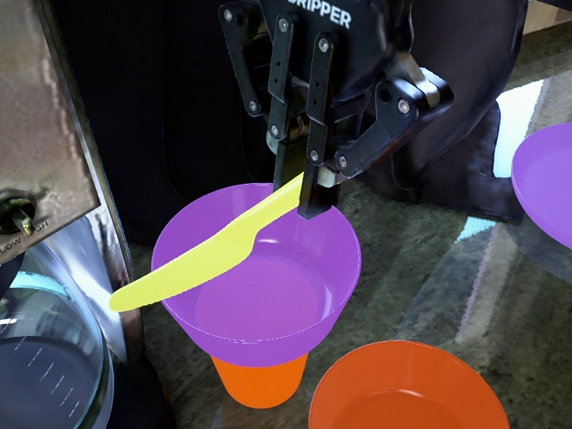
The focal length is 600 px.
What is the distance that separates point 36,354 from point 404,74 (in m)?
0.212

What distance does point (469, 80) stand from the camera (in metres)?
0.545

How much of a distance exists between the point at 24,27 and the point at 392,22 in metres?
0.139

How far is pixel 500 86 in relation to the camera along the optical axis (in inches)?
23.60

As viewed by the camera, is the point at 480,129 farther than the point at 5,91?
Yes

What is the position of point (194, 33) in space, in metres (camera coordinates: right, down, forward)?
(-0.071, -0.142, 0.466)

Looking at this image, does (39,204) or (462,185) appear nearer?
(39,204)

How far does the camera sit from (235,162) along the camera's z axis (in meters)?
0.534

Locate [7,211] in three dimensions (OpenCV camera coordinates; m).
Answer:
(-0.096, -0.001, 0.205)

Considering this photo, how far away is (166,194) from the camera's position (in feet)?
1.734

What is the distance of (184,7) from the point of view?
1.492 ft

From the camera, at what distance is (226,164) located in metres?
0.536

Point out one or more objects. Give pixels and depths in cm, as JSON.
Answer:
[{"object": "yellow knife", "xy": [167, 282], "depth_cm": 28.4}]

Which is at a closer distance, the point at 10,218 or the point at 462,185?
the point at 10,218

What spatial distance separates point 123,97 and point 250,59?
204 millimetres

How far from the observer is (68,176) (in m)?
0.222

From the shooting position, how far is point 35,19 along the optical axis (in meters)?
0.183

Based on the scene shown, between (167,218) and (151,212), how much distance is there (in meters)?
0.017
